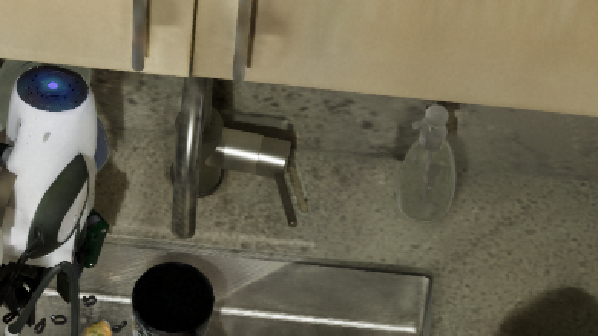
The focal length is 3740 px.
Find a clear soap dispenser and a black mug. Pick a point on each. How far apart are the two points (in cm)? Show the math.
Clear soap dispenser: pixel (436, 186), depth ≈ 390.8 cm
Black mug: pixel (166, 321), depth ≈ 402.0 cm
Gap across the image ≈ 31.7 cm
Depth gap = 402.0 − 390.8 = 11.2 cm
Distance = √(gap across the image² + depth gap²) = √(31.7² + 11.2²) = 33.6 cm
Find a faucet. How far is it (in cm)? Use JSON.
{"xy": [187, 191], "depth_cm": 364.7}
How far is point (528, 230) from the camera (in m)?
3.980
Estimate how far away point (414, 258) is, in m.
3.958
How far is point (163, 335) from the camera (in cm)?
389.2
